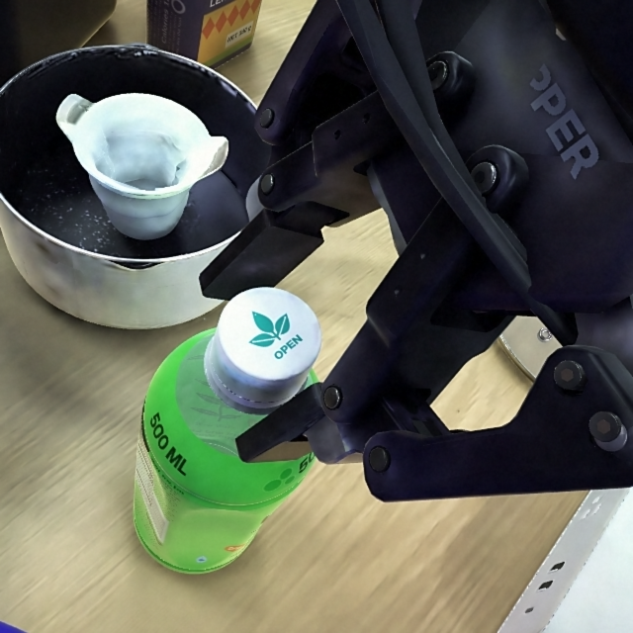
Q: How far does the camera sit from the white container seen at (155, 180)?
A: 41.5 cm
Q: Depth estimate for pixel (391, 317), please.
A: 12.8 cm
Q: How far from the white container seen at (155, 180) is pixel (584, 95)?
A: 34.5 cm
